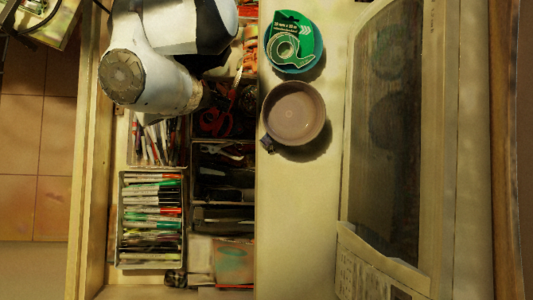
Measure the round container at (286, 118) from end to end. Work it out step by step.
Actual span ≈ 11.7 cm
Endpoints: (293, 80), (293, 146)
Span in the image = 146 - 80 = 66 px
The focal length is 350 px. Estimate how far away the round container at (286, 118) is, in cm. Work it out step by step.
Depth = focal length * actual span / span in the image = 350 * 11.7 / 66 = 62.0 cm
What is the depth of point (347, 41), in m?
0.717
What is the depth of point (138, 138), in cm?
83.2
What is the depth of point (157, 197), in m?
0.819
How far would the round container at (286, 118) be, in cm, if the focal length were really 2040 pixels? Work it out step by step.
Depth = focal length * actual span / span in the image = 2040 * 11.7 / 66 = 361.6 cm
